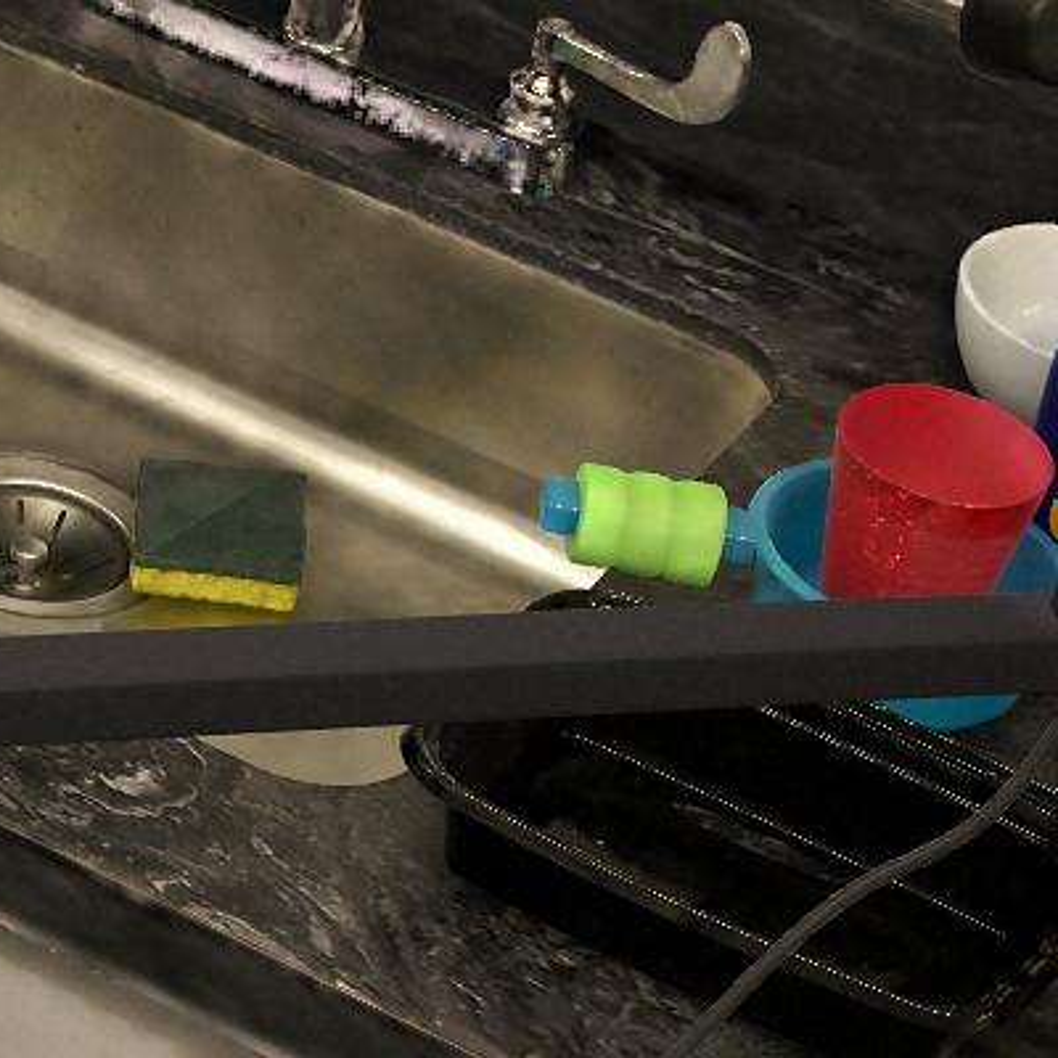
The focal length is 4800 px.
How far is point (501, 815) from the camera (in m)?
1.540
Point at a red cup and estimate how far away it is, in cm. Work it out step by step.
Location: (966, 495)
Edges: (830, 485), (1036, 509)
Size in the image = √((1036 − 830)² + (509 − 485)²) = 207 px
Physical size ≈ 7.3 cm
Depth = focal length × physical size / size in the image = 4800 × 7.3 / 207 = 169.3 cm
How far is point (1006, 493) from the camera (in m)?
1.732
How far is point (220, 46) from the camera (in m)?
2.033
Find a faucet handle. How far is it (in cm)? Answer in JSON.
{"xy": [710, 91], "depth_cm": 192.1}
